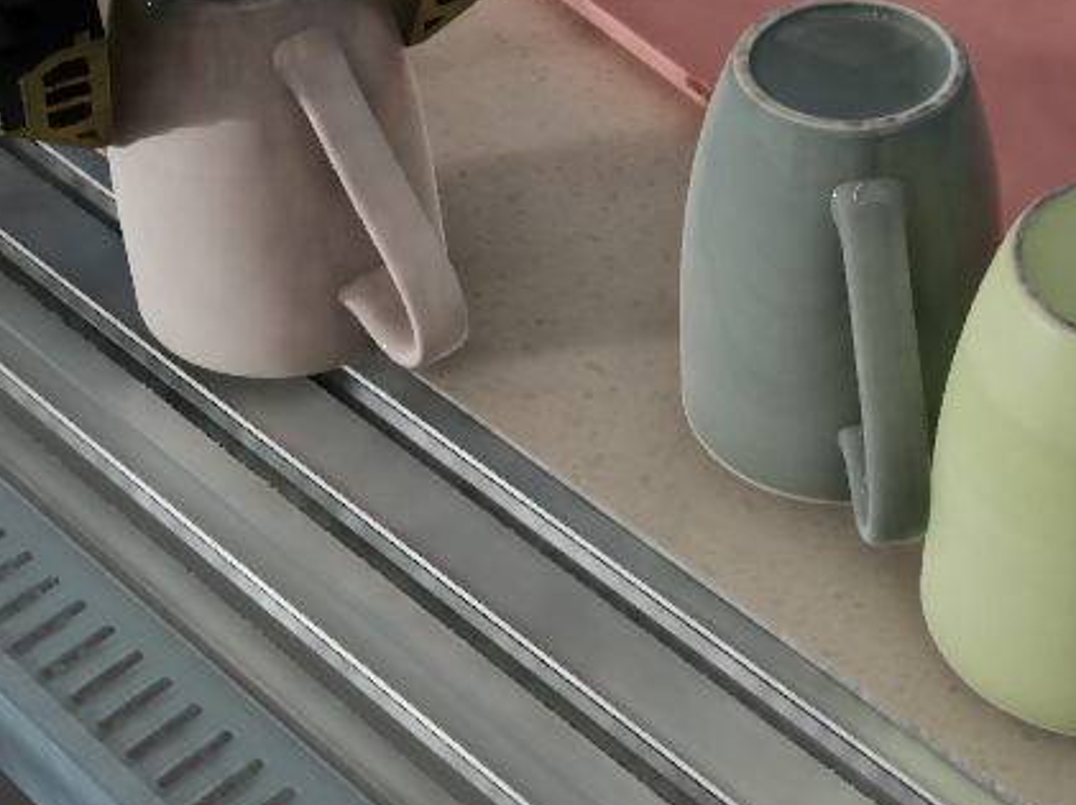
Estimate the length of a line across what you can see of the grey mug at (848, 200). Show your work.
Actual size ≈ 12.0 cm
Edges: (771, 490), (902, 2)
Size in pixels = √((902 - 771)² + (490 - 2)²) = 505 px
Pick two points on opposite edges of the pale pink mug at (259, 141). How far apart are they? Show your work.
Actual size ≈ 7.6 cm
Edges: (112, 174), (421, 105)
Size in pixels = √((421 - 112)² + (174 - 105)²) = 317 px
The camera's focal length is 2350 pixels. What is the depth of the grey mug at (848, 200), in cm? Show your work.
Depth = focal length · actual size / size in pixels = 2350 · 12.0 / 505 = 55.8 cm
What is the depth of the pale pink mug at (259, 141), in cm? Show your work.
Depth = focal length · actual size / size in pixels = 2350 · 7.6 / 317 = 56.3 cm
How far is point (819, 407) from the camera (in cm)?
54.2
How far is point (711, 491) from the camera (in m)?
0.566
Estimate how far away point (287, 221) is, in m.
0.558
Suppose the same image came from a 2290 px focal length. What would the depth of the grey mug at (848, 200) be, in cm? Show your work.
Depth = focal length · actual size / size in pixels = 2290 · 12.0 / 505 = 54.4 cm
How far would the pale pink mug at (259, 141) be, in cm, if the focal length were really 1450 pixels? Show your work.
Depth = focal length · actual size / size in pixels = 1450 · 7.6 / 317 = 34.8 cm
